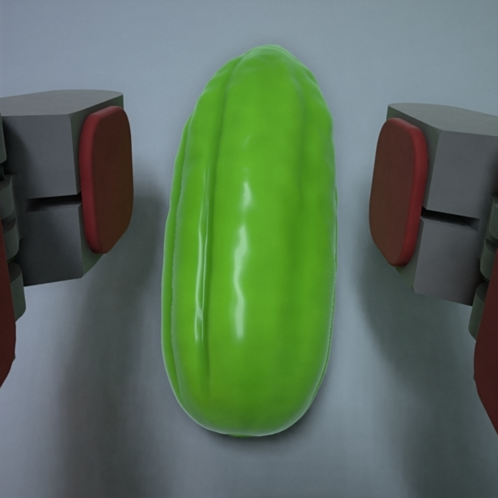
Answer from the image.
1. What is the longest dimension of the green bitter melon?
approximately 112mm
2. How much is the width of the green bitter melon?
approximately 48mm
